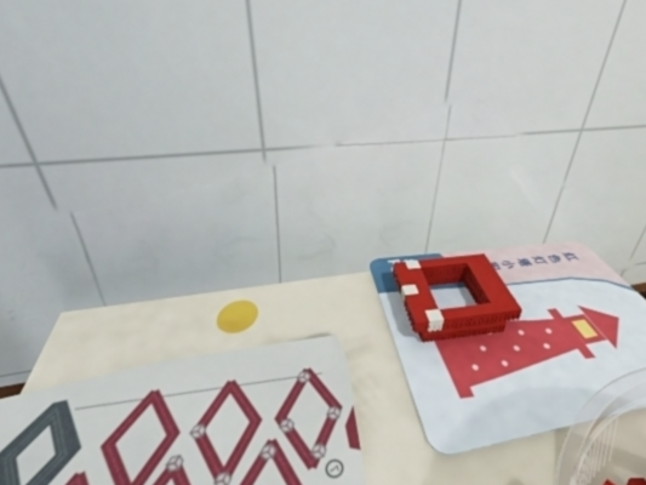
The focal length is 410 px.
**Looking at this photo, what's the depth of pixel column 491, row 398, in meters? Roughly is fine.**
0.21

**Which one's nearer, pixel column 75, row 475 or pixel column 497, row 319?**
pixel column 75, row 475

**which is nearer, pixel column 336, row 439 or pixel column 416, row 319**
pixel column 336, row 439

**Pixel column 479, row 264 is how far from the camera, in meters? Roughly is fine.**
0.27

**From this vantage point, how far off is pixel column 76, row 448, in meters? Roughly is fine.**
0.20

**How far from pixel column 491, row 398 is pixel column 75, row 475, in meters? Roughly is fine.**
0.19

